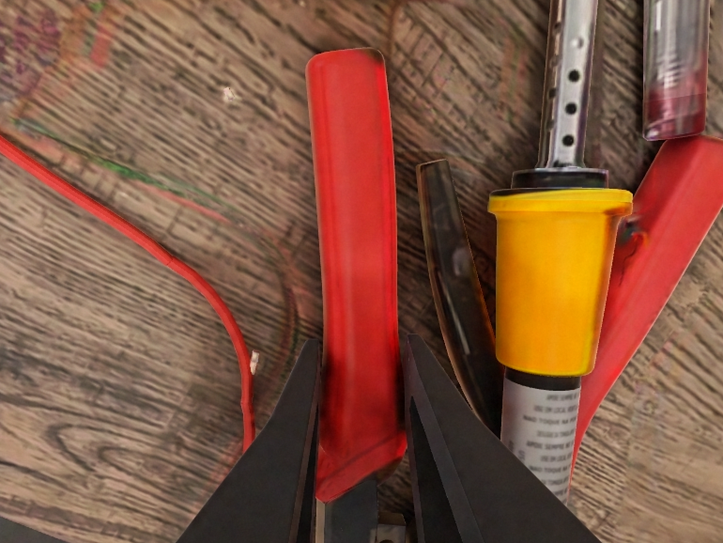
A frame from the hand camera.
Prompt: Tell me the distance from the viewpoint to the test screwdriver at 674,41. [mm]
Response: Its depth is about 124 millimetres.

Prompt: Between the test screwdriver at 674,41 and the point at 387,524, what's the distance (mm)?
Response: About 142 millimetres, straight-line.

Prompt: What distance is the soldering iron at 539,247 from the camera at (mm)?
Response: Estimated at 112 millimetres.

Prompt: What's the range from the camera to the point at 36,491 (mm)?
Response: Approximately 134 millimetres.

